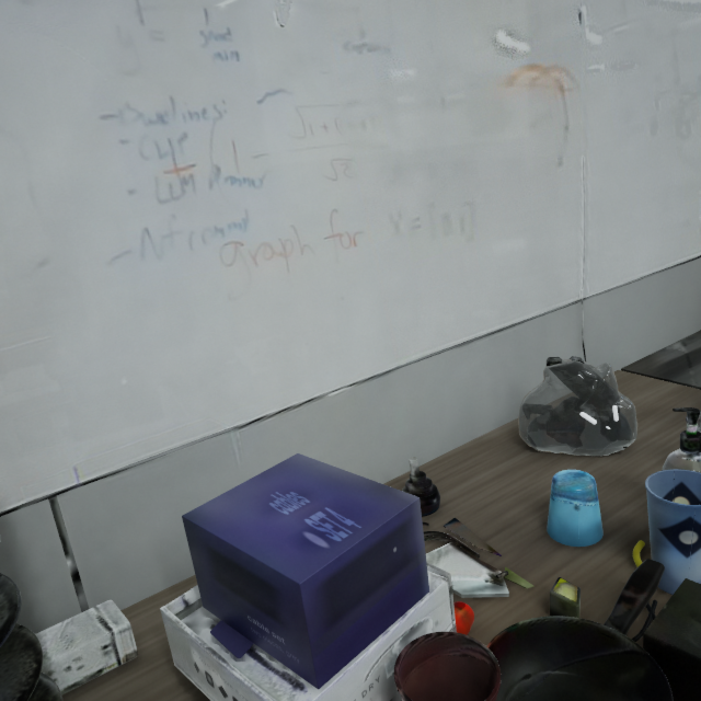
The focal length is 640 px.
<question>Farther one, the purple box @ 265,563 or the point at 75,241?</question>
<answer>I think the point at 75,241.</answer>
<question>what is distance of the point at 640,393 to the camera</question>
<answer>I'd say 135.6 centimeters.</answer>
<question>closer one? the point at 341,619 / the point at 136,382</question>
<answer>Pretty sure it's the point at 341,619.</answer>
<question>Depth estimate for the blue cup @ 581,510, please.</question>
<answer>Somewhere near 89.1 centimeters.</answer>
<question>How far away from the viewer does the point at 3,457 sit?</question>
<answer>77.4 centimeters from the camera.</answer>
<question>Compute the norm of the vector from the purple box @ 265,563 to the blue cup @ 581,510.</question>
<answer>Around 52.8 centimeters, point to point.</answer>
